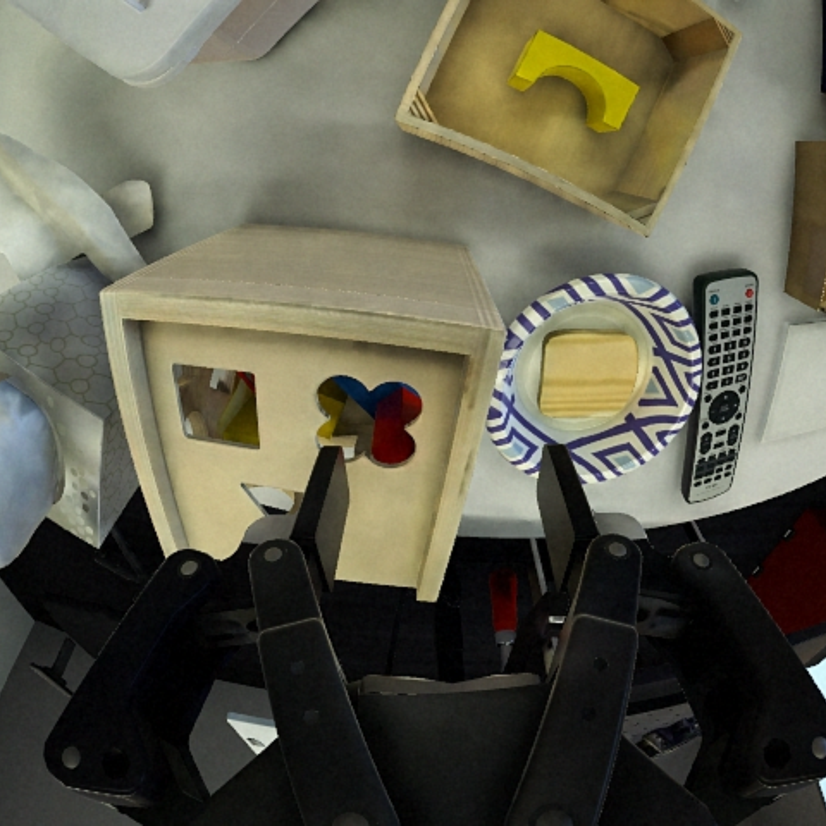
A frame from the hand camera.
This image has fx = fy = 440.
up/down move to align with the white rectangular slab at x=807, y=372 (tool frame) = Down: 3.7 cm.
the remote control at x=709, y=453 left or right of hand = Right.
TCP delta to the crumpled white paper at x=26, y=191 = Left: 24.0 cm, up: 11.3 cm and forward: 9.0 cm.
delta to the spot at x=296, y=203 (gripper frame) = Left: 8.5 cm, up: 6.8 cm and forward: 15.6 cm.
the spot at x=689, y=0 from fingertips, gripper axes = Right: 11.8 cm, up: 18.8 cm and forward: 9.7 cm.
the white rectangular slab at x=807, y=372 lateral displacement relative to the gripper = Right: 31.8 cm.
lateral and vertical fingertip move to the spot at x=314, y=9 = Left: 7.1 cm and up: 18.9 cm.
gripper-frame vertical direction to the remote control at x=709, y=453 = Down.
